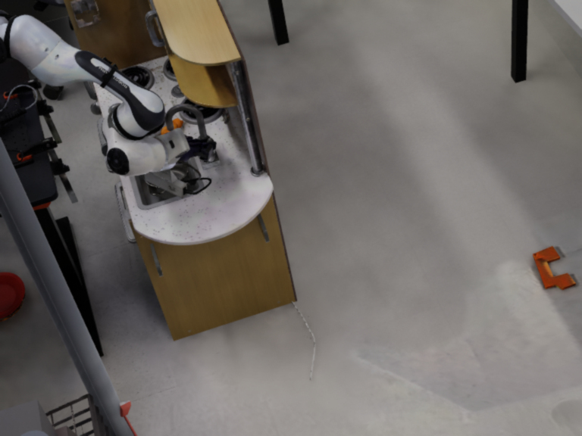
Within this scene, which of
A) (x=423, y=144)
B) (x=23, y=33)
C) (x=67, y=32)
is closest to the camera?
(x=23, y=33)

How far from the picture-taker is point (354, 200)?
369.2cm

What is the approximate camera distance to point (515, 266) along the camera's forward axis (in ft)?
11.23

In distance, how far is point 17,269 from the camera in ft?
12.12

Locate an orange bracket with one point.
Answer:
[546,258]

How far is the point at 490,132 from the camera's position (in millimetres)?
3816

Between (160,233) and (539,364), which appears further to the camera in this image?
(539,364)

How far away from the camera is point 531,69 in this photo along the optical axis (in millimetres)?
3994

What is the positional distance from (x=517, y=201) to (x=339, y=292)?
0.66 m

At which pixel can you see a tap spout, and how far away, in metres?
(170,111), 2.973 metres

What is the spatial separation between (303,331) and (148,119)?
0.96 m

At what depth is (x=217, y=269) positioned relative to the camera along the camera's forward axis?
3.24 metres

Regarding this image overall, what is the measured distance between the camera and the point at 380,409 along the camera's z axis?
3158mm

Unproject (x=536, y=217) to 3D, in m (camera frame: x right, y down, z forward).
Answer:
(0.775, -0.001, 3.541)

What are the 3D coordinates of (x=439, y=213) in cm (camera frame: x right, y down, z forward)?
(47.6, -1.3, 360.6)

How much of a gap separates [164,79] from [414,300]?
3.295ft

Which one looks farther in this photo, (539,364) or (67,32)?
(67,32)

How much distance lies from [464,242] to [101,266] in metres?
1.17

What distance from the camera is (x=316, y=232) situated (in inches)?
142.73
